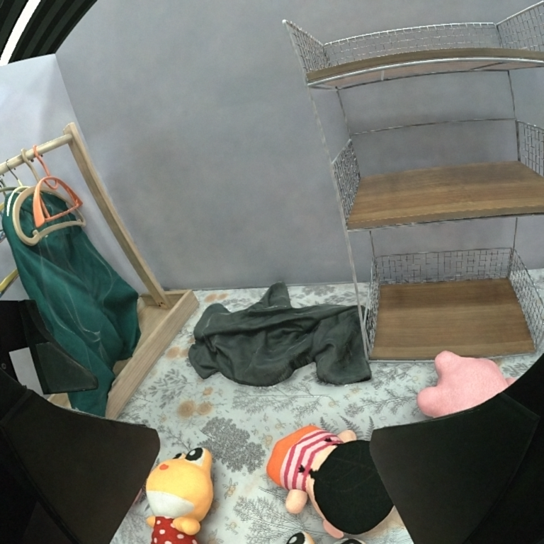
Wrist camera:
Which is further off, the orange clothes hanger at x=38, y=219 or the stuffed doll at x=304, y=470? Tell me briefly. The orange clothes hanger is farther.
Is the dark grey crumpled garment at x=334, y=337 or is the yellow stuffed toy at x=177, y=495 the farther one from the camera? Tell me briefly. The dark grey crumpled garment is the farther one.
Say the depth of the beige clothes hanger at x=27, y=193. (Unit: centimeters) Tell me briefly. Close to 35.7 centimetres.
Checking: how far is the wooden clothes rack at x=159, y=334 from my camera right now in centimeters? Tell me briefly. About 60.8 centimetres.
